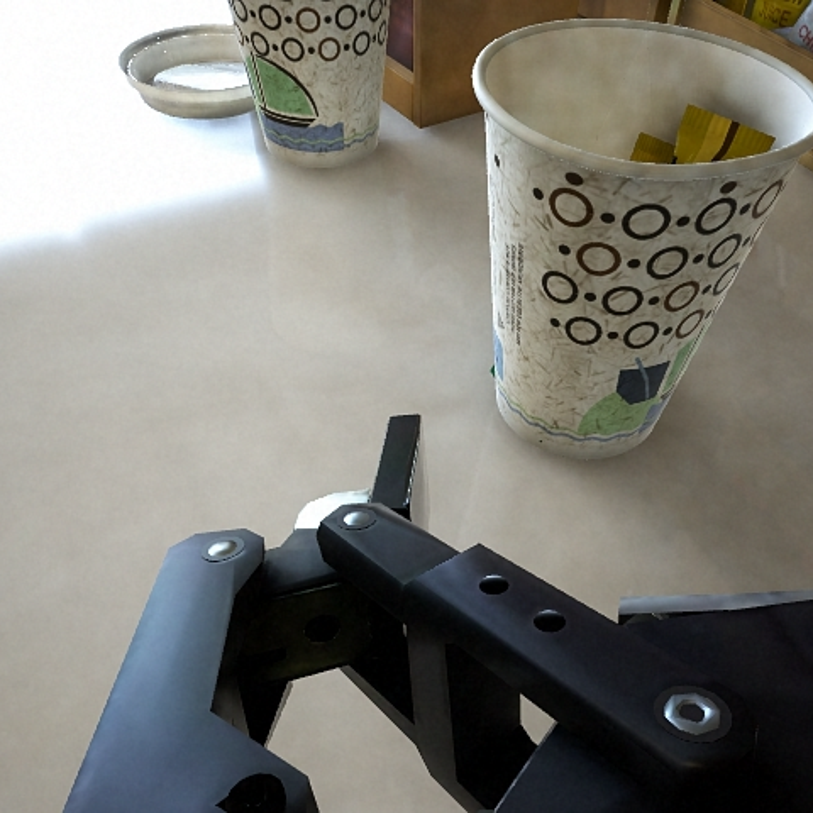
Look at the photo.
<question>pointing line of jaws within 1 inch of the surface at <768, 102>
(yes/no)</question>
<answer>No</answer>
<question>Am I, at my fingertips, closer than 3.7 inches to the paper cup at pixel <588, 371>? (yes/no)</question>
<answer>Yes</answer>
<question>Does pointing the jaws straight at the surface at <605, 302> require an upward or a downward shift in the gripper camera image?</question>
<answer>Up</answer>
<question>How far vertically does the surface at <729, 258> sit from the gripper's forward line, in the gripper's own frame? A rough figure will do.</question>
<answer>Up 1 inch</answer>
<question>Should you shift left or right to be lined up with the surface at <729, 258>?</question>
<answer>Right</answer>
